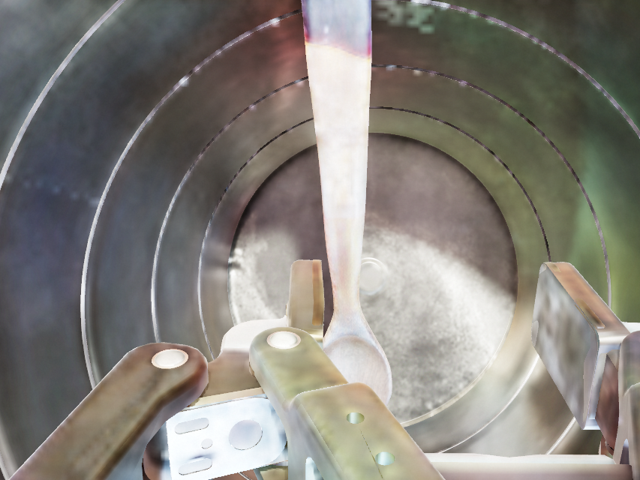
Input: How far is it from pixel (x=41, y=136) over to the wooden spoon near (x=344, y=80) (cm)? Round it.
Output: 10 centimeters
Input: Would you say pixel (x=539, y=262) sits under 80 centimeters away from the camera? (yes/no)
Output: yes
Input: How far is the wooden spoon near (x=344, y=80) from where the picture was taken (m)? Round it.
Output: 0.24 meters
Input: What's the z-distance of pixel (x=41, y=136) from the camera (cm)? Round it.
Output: 22 centimeters
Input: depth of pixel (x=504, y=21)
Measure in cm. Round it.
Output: 26 centimeters
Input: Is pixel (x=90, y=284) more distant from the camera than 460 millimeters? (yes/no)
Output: no
